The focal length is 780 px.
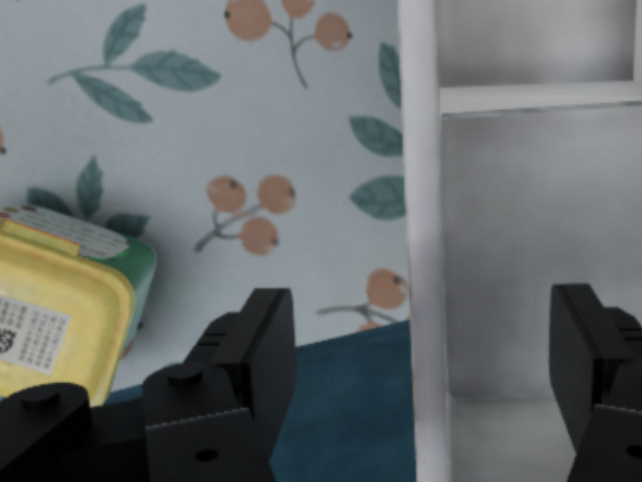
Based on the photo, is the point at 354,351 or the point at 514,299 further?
the point at 354,351

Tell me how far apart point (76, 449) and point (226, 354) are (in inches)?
1.03

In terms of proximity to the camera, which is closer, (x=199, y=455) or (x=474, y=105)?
(x=199, y=455)

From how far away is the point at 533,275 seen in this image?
19.3 centimetres

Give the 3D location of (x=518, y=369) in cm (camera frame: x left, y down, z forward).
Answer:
(-5.1, 3.4, 20.1)

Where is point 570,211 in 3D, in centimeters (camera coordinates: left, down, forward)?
(-6.1, -0.7, 18.7)

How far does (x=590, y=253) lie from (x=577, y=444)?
7.2 cm

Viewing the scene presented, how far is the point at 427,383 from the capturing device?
143 millimetres

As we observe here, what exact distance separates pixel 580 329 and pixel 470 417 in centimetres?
7.5

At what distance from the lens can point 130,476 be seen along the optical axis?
0.370ft

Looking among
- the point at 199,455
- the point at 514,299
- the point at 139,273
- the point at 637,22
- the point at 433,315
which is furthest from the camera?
the point at 139,273

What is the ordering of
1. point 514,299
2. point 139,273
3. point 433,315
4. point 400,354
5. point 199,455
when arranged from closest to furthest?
point 199,455 → point 433,315 → point 514,299 → point 139,273 → point 400,354

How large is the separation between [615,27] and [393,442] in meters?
0.302

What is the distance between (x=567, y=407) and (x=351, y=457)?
0.310m

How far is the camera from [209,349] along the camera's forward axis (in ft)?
0.455

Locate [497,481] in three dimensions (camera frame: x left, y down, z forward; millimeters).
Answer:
(-39, 53, 171)

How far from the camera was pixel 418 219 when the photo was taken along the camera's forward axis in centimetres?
13.4

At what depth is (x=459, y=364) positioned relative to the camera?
202mm

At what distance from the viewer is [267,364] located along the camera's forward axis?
13.5 centimetres

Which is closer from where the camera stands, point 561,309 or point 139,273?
point 561,309

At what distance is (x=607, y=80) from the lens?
0.177 m

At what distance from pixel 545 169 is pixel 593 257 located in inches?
1.02

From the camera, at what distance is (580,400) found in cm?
12.6
